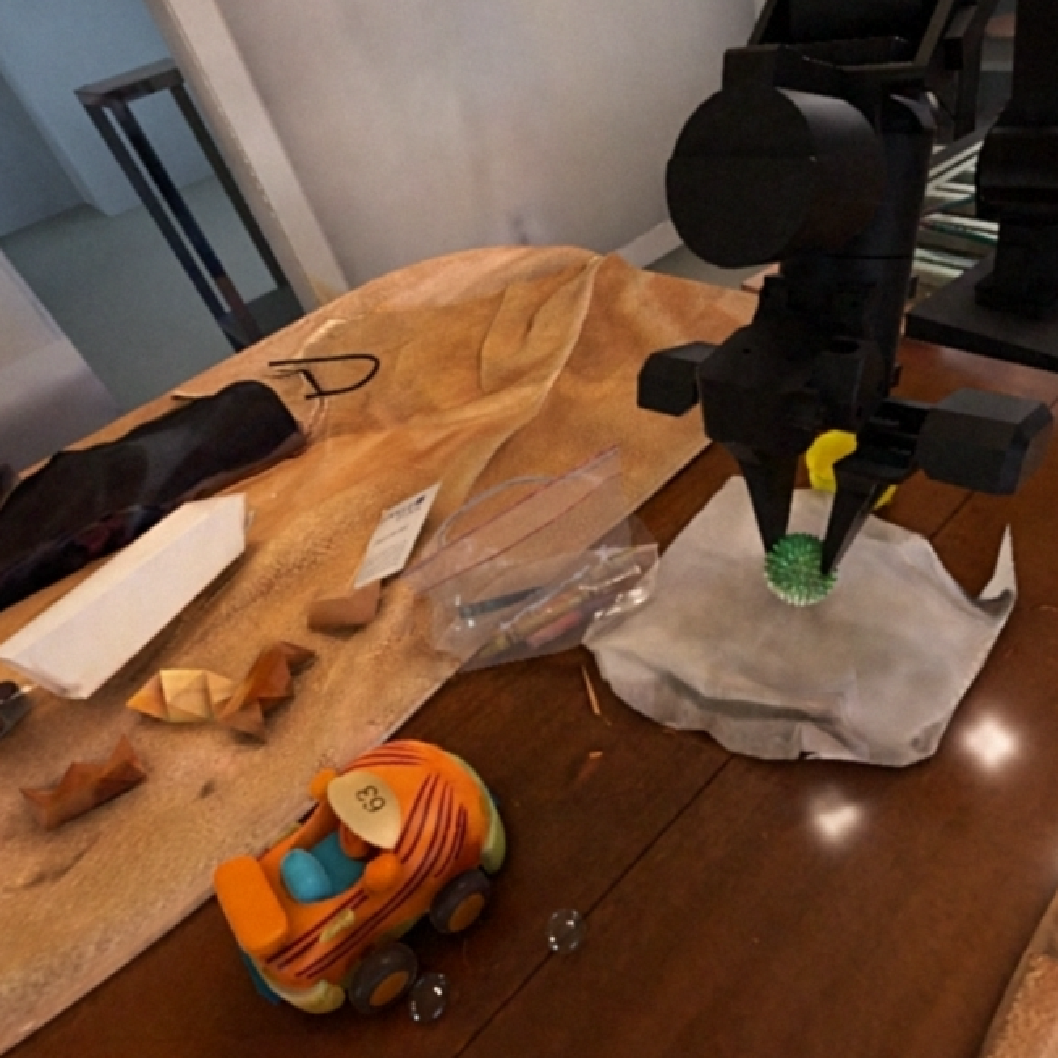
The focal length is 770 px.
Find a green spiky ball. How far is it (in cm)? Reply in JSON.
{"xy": [787, 570], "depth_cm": 39.5}
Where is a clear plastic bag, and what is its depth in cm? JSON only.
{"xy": [528, 571], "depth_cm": 44.9}
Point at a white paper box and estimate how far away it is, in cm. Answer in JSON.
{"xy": [75, 651], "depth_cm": 45.8}
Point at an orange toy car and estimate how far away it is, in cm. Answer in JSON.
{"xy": [408, 838], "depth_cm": 33.1}
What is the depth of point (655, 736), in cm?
40.6
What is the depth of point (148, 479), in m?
0.648
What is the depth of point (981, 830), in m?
0.336
